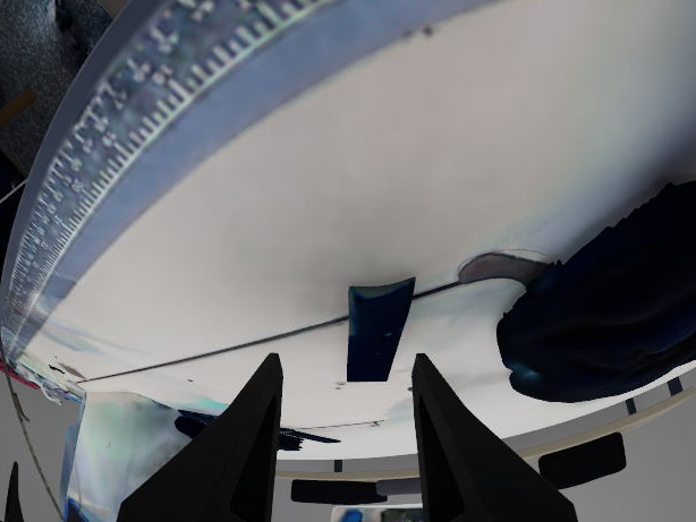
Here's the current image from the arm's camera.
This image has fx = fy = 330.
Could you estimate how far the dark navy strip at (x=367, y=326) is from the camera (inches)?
roughly 5.0 in
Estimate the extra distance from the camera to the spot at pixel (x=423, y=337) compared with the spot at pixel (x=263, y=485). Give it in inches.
roughly 2.2 in
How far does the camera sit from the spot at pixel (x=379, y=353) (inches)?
roughly 5.8 in
